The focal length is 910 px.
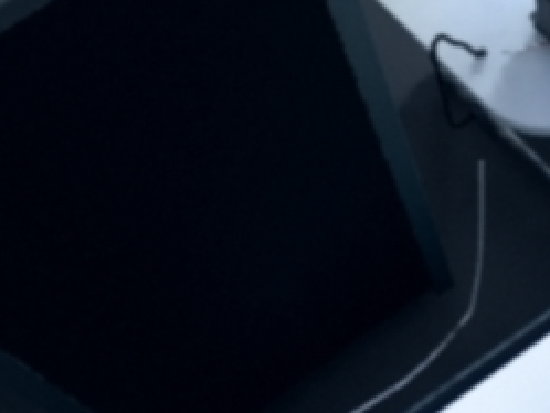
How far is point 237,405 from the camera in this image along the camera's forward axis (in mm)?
1238

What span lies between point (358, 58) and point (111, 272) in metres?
0.327

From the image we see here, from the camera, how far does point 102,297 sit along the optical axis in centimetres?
94.7

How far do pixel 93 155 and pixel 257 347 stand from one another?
17.32 inches

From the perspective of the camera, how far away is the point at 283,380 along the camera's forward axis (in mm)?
1257

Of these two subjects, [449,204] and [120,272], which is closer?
[120,272]

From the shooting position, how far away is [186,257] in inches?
38.18

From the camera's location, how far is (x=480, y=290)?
1298 mm

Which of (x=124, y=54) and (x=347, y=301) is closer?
(x=124, y=54)

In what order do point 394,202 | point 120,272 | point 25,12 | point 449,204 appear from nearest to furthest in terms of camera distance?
point 25,12 < point 120,272 < point 394,202 < point 449,204

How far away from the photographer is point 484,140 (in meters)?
1.429

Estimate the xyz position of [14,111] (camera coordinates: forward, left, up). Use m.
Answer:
(0.739, 0.206, 0.075)

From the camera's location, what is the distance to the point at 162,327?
1034mm

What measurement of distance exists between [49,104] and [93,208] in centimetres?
13.5

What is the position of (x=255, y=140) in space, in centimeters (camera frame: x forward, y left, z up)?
(89.9, 1.9, 6.5)

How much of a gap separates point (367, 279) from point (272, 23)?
0.476 meters

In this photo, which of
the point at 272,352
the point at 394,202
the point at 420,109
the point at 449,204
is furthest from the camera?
the point at 420,109

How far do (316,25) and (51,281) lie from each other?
0.353 m

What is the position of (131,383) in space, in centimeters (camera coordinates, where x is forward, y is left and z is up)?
(107.7, 16.6, -20.6)

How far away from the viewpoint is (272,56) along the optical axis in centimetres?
83.3

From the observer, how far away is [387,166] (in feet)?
3.406

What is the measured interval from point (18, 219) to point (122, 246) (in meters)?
0.120
